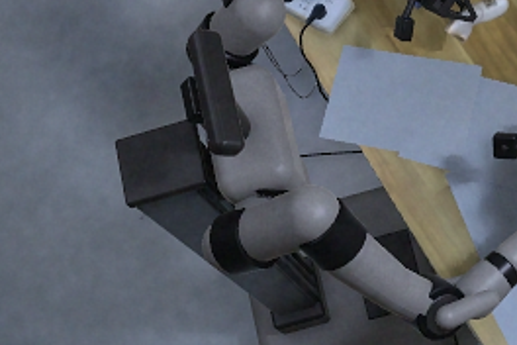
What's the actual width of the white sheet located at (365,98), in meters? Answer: About 0.21 m, judging by the image.
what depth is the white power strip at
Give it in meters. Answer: The white power strip sits about 2.07 m away.
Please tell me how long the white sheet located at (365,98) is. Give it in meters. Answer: Estimated 0.30 m.
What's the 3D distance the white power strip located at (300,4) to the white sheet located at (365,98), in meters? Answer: Best guess: 0.25 m.
